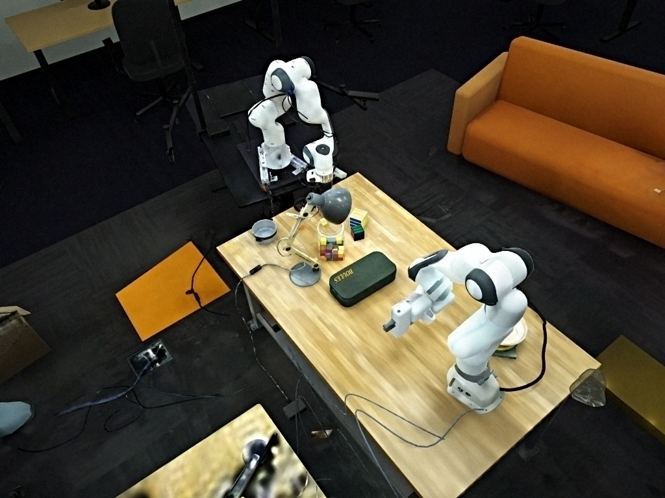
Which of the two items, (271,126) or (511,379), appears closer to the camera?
(511,379)

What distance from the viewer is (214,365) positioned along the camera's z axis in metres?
2.966

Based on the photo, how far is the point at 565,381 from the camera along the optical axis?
201.9 cm

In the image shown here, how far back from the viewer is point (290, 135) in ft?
10.146

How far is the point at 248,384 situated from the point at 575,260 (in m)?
2.226

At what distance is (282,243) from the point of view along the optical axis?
2.574 meters

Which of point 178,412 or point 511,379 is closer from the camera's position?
point 511,379

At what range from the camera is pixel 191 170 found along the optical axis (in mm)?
4155

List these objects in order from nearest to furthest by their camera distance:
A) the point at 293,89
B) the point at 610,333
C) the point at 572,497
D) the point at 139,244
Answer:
the point at 293,89 < the point at 572,497 < the point at 610,333 < the point at 139,244

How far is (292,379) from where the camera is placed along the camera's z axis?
288.8cm

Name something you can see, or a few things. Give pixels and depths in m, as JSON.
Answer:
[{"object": "grey pot", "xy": [269, 230], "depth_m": 2.634}, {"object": "dark green case", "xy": [348, 283], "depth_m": 2.297}, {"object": "clear jar", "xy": [334, 248], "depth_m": 2.406}, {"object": "grey desk lamp", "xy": [339, 205], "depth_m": 2.068}]

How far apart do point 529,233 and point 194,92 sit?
2366mm

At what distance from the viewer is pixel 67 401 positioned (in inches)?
112.42

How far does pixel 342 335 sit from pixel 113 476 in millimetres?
1422

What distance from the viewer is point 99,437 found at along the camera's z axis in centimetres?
271.0

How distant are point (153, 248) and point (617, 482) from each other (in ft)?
10.038

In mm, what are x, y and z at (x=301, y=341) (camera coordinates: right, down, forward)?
(-134, 394, 2191)

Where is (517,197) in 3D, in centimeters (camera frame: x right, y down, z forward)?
(136.5, -38.0, 379.2)
